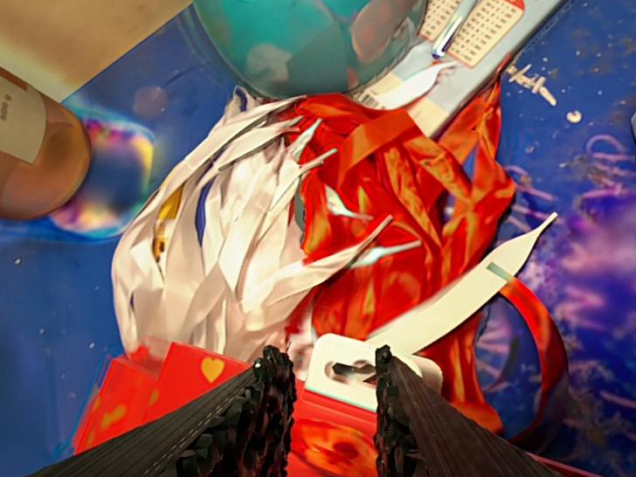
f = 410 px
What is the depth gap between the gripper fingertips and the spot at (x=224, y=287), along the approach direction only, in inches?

5.2 inches

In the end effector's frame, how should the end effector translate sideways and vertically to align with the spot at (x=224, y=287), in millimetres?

left by 71 millimetres and down by 41 millimetres

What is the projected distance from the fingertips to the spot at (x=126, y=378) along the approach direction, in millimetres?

104 millimetres

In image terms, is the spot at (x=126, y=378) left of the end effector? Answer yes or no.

yes

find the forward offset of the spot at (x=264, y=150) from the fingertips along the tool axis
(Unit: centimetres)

17.8 centimetres

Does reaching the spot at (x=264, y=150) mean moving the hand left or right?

left

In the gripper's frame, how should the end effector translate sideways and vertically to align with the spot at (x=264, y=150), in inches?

left by 2.1 inches and up by 1.2 inches

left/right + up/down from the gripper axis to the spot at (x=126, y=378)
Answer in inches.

left by 4.6 inches and down by 3.1 inches

